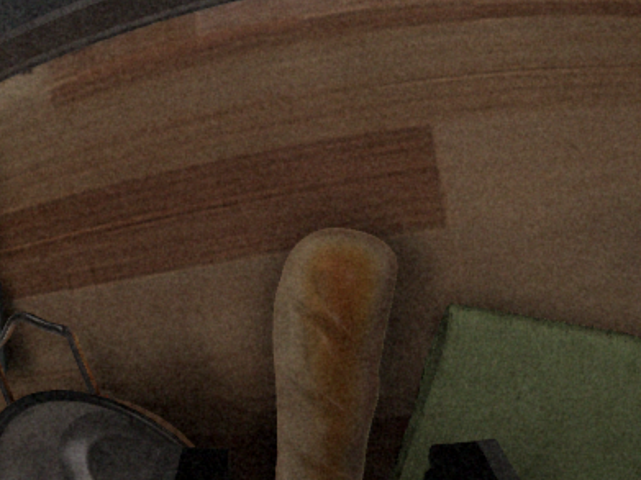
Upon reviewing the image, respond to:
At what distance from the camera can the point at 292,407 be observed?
0.425ft

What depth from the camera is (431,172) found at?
5.70 inches

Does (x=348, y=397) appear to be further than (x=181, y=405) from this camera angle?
No

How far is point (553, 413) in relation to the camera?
146 millimetres

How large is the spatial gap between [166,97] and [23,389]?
12.3cm

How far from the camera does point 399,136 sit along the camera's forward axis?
0.14 meters

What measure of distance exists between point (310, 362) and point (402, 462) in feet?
0.19

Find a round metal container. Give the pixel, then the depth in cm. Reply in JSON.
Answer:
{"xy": [86, 438], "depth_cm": 16.1}

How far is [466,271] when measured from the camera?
5.84 inches

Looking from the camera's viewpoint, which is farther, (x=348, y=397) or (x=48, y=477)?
(x=48, y=477)

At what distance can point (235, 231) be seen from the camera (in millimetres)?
150

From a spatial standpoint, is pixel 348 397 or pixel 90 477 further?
pixel 90 477

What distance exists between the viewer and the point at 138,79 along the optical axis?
0.14 metres

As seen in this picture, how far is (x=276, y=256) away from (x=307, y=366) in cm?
3.8

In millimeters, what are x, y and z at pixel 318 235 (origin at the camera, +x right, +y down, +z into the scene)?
(0, -1, 132)

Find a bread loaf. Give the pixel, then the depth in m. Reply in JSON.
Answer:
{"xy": [348, 335], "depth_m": 0.128}

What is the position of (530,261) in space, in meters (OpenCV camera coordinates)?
(0.066, 0.005, 0.147)

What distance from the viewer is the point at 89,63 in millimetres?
144

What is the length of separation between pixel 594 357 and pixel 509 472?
76 mm
